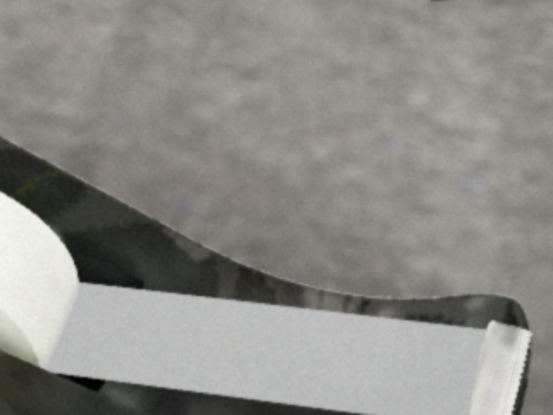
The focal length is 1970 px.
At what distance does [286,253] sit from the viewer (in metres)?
0.408

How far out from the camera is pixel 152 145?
42.3 cm

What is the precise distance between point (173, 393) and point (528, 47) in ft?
0.521

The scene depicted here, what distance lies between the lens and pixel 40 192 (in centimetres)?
34.4

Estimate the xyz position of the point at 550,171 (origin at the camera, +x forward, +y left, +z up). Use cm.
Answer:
(42.9, -5.9, 0.8)

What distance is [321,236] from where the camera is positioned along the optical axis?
0.413 m

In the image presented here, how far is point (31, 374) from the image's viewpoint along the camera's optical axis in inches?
12.73

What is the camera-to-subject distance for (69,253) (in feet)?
1.117

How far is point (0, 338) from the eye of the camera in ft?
1.069

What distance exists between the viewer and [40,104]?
0.425 metres

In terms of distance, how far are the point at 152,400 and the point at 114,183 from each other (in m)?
0.093

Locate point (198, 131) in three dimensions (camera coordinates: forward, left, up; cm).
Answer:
(43.0, 1.7, 1.7)

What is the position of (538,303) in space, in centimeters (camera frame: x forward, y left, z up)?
(40.7, -5.4, -2.0)

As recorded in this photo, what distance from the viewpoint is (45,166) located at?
34.8cm

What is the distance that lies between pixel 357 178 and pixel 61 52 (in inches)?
2.83

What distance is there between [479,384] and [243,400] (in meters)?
0.041
